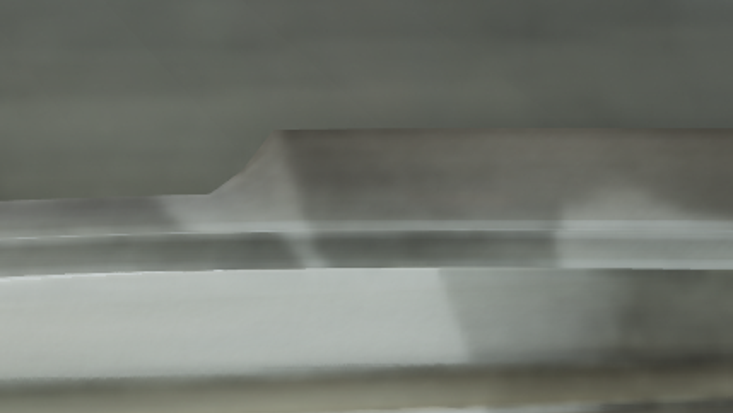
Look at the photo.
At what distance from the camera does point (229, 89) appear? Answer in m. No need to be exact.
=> 0.19 metres.
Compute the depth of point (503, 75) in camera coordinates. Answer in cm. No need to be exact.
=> It's roughly 18 centimetres from the lens.
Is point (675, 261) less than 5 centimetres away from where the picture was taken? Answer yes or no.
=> No
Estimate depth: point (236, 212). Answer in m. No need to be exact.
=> That's 0.11 metres.
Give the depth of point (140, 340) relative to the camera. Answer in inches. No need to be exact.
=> Somewhere near 7 inches.
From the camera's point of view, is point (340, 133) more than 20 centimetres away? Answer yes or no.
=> No
